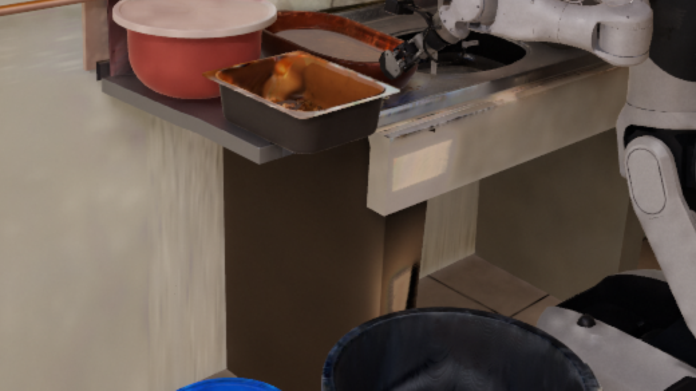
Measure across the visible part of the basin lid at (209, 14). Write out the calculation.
Real size ≈ 34.1 cm
Edge pixels: (112, 14), (276, 14)
Size in the image = 276 - 112 = 164 px
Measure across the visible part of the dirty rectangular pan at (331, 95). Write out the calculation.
Real size ≈ 35.8 cm
Edge pixels: (214, 69), (374, 131)
Size in the image = sqrt((374 - 214)^2 + (131 - 69)^2) = 172 px
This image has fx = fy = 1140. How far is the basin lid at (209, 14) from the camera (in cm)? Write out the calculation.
Depth = focal length * real size / size in the image = 1140 * 34.1 / 164 = 237.0 cm
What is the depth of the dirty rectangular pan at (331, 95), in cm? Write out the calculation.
Depth = focal length * real size / size in the image = 1140 * 35.8 / 172 = 237.3 cm
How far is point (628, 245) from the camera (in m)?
3.41
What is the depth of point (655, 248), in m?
2.69
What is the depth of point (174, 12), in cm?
243.9
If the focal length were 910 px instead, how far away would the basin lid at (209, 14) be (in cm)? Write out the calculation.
Depth = focal length * real size / size in the image = 910 * 34.1 / 164 = 189.2 cm
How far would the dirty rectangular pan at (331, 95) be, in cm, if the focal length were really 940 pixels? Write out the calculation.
Depth = focal length * real size / size in the image = 940 * 35.8 / 172 = 195.7 cm
